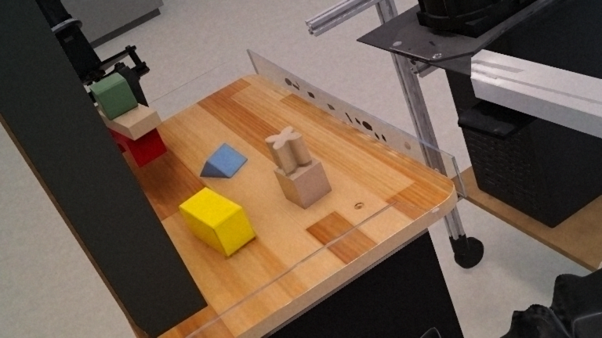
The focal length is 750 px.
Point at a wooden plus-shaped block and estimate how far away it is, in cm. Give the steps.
Pixel: (296, 150)
Endpoints: (279, 133), (296, 164)
Span in pixels = sqrt((296 - 279)**2 + (164 - 133)**2) = 35 px
Physical span ~ 2.8 cm
Depth = focal length * physical span / span in pixels = 750 * 2.8 / 35 = 60.0 cm
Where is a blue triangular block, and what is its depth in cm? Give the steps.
Pixel: (216, 163)
Endpoints: (211, 177), (235, 150)
Span in pixels = sqrt((235 - 211)**2 + (177 - 150)**2) = 36 px
Physical span ~ 3.4 cm
Depth = focal length * physical span / span in pixels = 750 * 3.4 / 36 = 70.8 cm
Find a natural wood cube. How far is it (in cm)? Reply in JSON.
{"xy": [301, 192], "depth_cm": 59.0}
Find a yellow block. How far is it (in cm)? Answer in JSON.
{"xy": [210, 211], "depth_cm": 58.4}
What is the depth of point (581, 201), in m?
1.028
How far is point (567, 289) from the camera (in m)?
0.443
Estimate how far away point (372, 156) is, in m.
0.629
